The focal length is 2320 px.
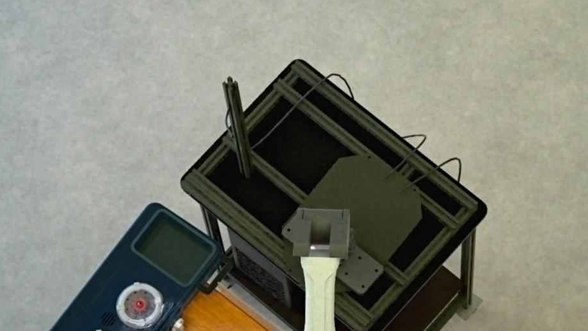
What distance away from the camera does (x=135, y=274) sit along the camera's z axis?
14.294 ft

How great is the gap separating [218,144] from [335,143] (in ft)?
0.750

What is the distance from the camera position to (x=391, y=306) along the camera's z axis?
4387 millimetres

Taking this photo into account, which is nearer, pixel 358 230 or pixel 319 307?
pixel 319 307

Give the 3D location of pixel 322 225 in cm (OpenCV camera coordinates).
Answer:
(4.9, 10.2, 396.3)

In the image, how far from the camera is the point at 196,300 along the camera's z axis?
4.376 m

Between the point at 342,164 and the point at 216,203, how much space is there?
25.3 centimetres

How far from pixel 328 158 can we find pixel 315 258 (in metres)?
0.616

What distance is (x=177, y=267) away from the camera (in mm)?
4391

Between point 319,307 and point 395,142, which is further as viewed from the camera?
point 395,142

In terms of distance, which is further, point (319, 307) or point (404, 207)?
point (404, 207)

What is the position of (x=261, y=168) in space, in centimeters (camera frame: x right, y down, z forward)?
(-6.2, 0.6, 446.2)

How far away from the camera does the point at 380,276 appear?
4.411 meters

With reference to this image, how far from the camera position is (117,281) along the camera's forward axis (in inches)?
171.49

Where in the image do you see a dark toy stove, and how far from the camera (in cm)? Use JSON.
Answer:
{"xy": [169, 256], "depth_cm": 440.1}

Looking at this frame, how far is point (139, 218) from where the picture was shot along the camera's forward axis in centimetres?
439.8

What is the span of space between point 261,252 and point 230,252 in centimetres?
54.2

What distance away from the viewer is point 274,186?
4.490 metres
